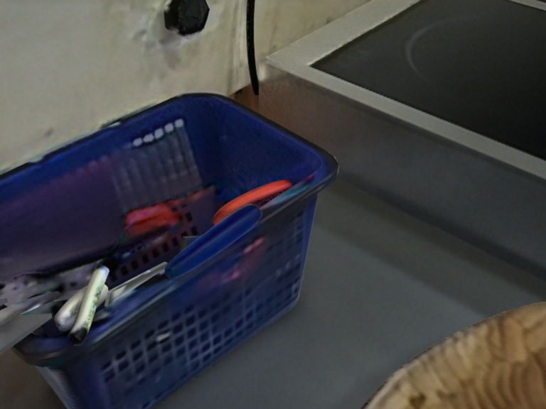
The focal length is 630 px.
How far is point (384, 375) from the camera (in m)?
0.516
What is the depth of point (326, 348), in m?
0.536
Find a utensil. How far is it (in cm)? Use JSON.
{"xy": [11, 317], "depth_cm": 34.9}
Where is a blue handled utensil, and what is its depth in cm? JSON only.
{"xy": [194, 246], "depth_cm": 40.9}
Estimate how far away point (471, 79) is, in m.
0.619
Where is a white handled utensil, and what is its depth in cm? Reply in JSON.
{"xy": [71, 316], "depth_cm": 36.4}
